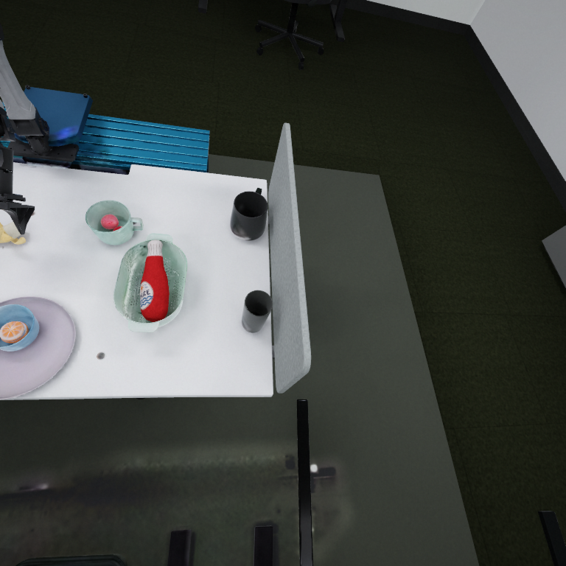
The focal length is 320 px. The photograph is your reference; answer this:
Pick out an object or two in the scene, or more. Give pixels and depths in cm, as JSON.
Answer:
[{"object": "green cup", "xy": [119, 212], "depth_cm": 104.2}, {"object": "red sauce bottle", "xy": [158, 309], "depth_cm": 88.4}]

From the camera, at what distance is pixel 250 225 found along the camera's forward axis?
105.5cm

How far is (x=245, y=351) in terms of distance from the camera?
3.112ft

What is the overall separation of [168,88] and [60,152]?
5.057 feet

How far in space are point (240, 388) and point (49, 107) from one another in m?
1.158

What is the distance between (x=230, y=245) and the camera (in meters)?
1.109

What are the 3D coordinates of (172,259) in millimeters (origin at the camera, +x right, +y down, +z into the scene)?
(-345, -73, 1007)

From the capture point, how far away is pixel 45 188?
1067mm

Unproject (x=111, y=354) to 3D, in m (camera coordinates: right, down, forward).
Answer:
(-0.465, 0.195, 0.872)

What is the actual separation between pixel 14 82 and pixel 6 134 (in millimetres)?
252

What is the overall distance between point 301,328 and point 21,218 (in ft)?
2.513

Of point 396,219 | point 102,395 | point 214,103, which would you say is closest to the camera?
point 102,395

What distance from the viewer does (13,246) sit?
0.956 metres

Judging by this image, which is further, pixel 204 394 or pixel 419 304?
pixel 419 304

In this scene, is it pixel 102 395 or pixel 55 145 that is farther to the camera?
pixel 55 145

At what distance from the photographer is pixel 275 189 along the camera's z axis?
3.568ft

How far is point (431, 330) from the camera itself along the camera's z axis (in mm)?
1800

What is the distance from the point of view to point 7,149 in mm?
752
